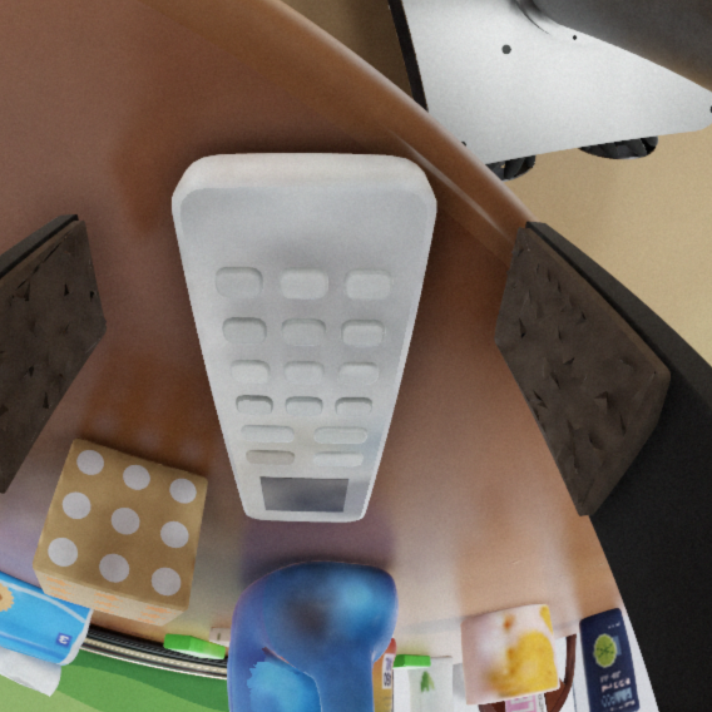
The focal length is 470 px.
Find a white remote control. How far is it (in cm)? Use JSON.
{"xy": [344, 263], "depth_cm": 8.3}
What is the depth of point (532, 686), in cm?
29.0
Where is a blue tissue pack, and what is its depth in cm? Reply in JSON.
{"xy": [11, 634], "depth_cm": 35.8}
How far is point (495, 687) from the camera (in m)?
0.304
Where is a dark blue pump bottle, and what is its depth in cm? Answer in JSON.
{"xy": [611, 680], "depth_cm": 39.7}
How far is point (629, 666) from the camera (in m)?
0.398
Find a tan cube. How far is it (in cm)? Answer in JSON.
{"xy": [124, 509], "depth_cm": 14.7}
